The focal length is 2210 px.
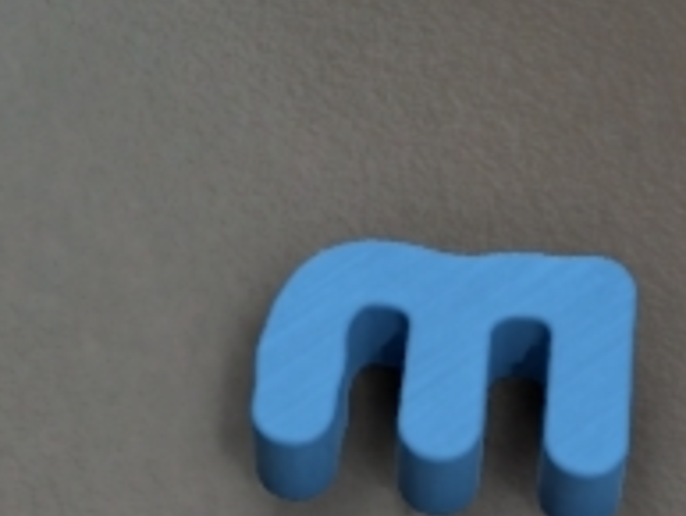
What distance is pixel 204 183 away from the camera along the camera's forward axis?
0.762 feet

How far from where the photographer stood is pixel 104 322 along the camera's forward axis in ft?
0.73

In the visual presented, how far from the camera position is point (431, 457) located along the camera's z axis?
0.656 ft

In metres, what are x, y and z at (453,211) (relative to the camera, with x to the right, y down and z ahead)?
(0.011, -0.005, 0.230)

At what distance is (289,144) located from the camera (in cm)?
23.5

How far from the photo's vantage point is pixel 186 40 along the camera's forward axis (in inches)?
9.61

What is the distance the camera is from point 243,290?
0.22 metres

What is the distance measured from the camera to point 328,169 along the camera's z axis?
9.18 inches

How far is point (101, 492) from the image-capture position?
0.21 meters

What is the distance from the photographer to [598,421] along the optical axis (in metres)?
0.20
